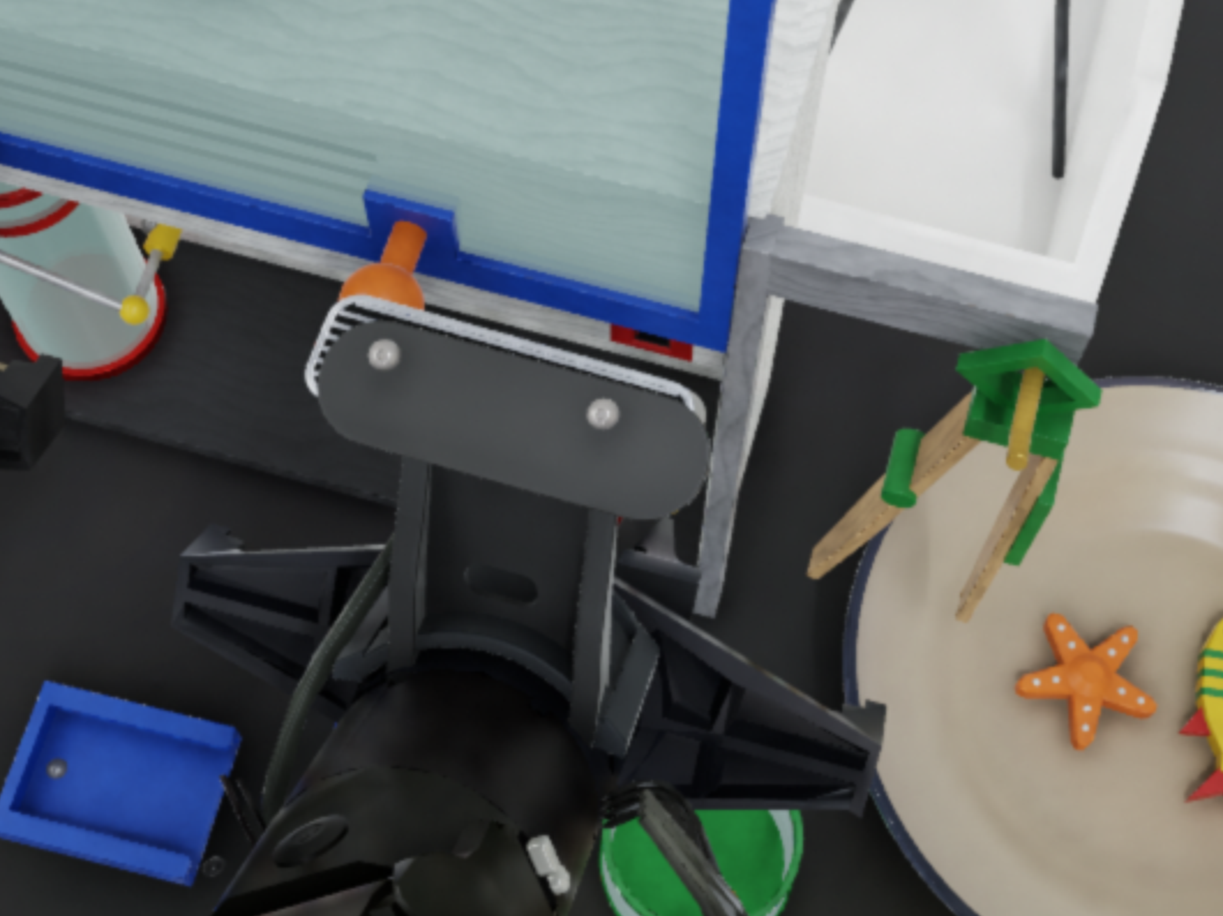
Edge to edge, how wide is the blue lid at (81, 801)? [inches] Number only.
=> 2.8
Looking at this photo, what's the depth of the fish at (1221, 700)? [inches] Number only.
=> 25.8
